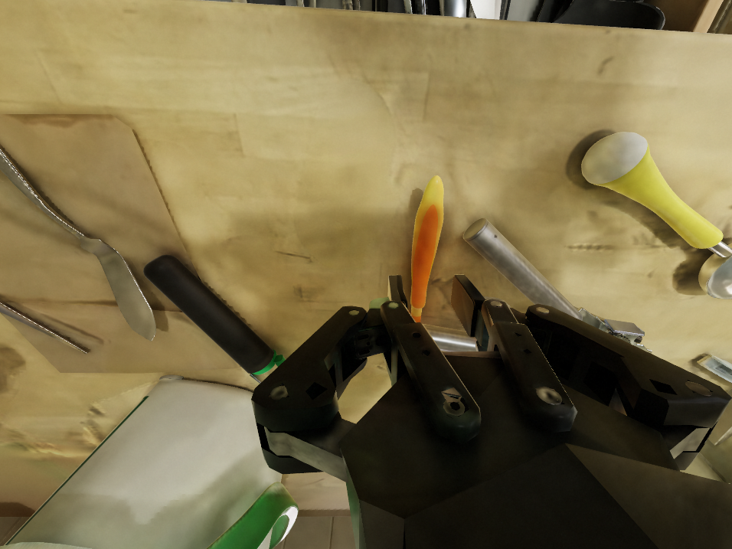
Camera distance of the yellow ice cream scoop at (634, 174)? 13.0 cm.
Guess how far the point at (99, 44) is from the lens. 12.8 cm.
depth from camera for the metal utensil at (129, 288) 19.4 cm.
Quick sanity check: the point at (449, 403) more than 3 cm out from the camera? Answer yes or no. Yes.
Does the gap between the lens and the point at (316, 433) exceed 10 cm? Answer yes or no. No.
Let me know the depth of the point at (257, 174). 16.0 cm.
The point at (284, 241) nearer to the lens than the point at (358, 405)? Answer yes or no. Yes.
